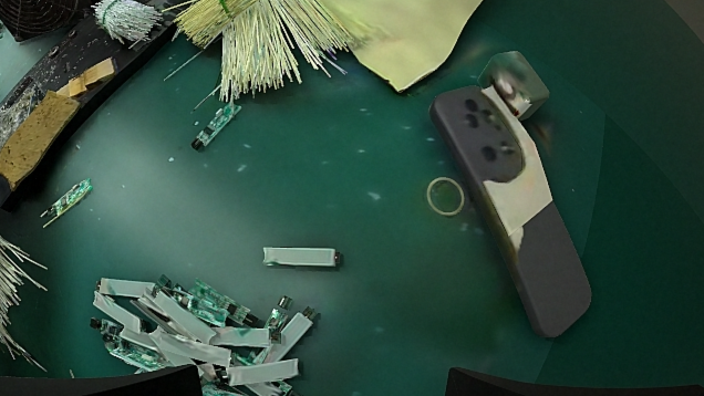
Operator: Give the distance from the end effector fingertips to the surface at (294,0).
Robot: 22.3 cm
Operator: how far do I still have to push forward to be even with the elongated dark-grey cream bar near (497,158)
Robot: 8.2 cm
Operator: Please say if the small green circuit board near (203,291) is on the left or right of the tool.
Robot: Left
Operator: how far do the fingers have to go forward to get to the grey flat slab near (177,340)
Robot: 3.7 cm
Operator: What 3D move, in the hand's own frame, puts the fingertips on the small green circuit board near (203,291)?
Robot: 5.9 cm left, then 1.3 cm up, then 5.5 cm forward
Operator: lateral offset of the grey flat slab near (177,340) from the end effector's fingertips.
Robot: 6.7 cm left
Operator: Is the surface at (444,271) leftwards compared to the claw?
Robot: Nope
